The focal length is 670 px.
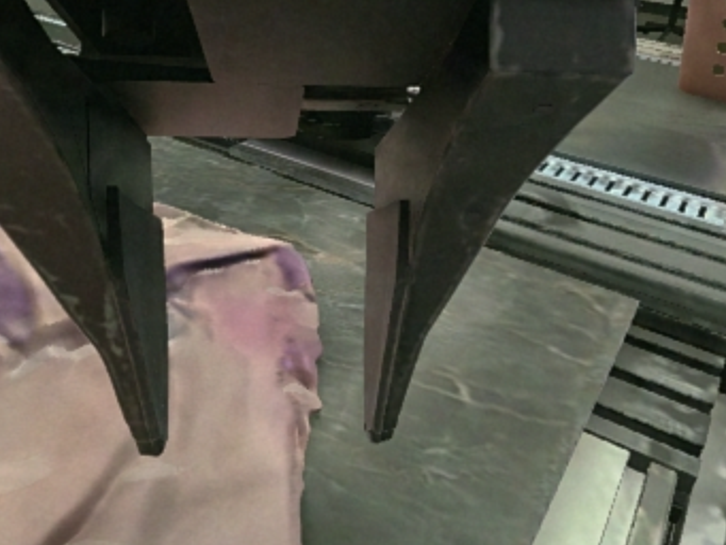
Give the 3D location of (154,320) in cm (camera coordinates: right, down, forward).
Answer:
(-4.9, 1.1, 16.0)

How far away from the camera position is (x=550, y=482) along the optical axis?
0.238m

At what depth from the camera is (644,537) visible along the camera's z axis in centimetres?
24.1

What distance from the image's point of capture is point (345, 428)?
0.830 feet

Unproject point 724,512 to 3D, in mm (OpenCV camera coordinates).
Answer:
(152, 100, 280)

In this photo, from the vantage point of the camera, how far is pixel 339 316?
31.1 cm

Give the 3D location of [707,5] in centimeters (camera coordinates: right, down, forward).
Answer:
(30.9, -23.9, 57.8)

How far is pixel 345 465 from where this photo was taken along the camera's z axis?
0.239 metres

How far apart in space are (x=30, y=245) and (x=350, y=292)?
215mm

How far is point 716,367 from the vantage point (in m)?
0.320

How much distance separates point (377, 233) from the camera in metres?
0.164

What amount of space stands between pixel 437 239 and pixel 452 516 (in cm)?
12.9

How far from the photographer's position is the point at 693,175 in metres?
0.463

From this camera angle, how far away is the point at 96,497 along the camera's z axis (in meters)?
0.216

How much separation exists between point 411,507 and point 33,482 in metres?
0.123
